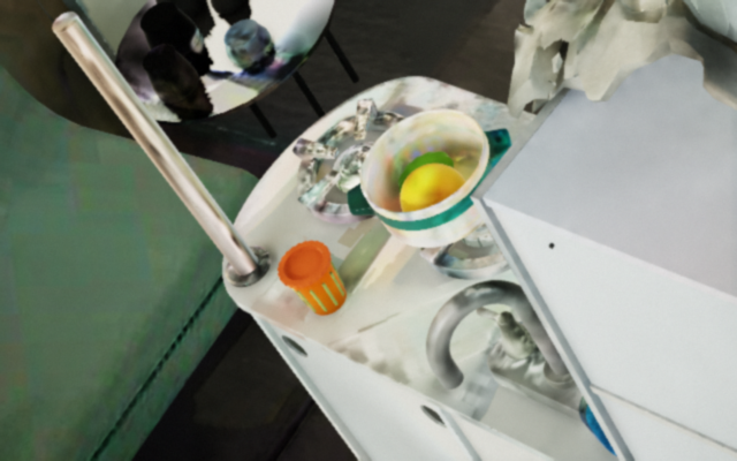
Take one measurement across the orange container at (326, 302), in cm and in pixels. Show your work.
Physical size ~ 4.0 cm
Edge pixels: (307, 305), (341, 280)
Size in pixels = sqrt((341 - 307)**2 + (305 - 280)**2) = 42 px
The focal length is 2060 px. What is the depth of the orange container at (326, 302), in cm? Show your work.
Depth = focal length * physical size / size in pixels = 2060 * 4.0 / 42 = 196.2 cm
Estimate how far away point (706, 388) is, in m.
1.385
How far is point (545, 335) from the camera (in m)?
1.673
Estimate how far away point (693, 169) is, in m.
1.311
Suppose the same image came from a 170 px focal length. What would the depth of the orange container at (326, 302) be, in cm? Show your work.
Depth = focal length * physical size / size in pixels = 170 * 4.0 / 42 = 16.2 cm
